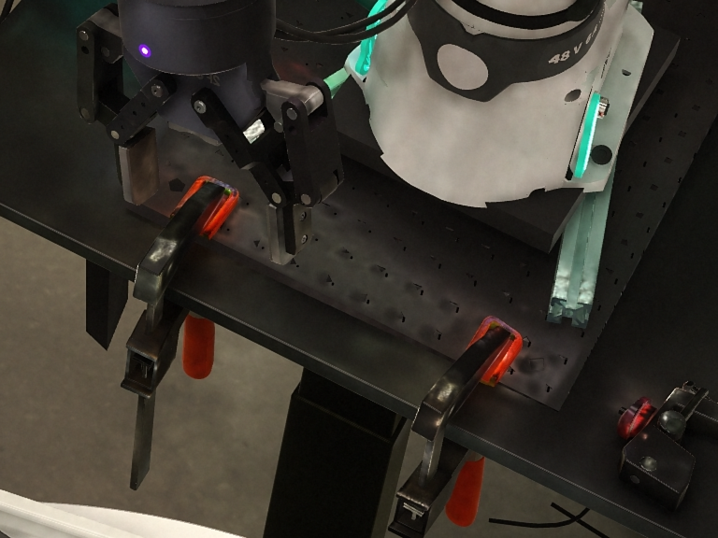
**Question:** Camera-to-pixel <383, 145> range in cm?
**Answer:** 178

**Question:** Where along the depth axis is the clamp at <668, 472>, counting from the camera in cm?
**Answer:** 169

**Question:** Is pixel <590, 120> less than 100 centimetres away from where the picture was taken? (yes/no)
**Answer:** no

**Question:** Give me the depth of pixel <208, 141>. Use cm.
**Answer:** 136

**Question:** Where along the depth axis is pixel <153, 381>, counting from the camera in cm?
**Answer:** 179

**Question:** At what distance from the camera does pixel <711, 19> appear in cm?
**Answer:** 193

